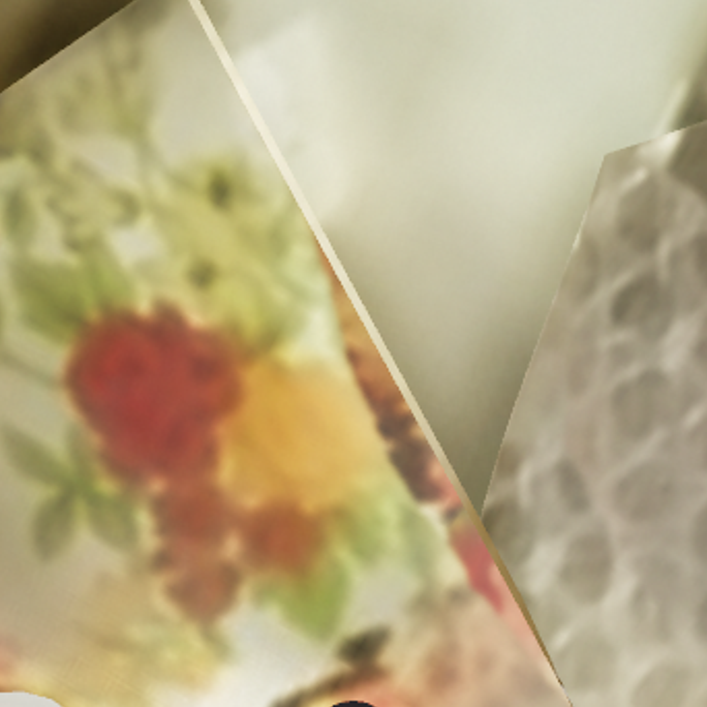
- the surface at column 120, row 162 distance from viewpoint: 15.9 centimetres
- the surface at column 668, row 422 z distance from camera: 16.9 centimetres
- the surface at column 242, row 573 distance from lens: 17.4 centimetres
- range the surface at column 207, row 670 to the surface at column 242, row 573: 1.1 centimetres
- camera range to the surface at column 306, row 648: 17.7 centimetres
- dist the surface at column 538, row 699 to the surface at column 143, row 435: 4.5 centimetres
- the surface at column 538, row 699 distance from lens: 17.6 centimetres
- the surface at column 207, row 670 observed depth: 17.9 centimetres
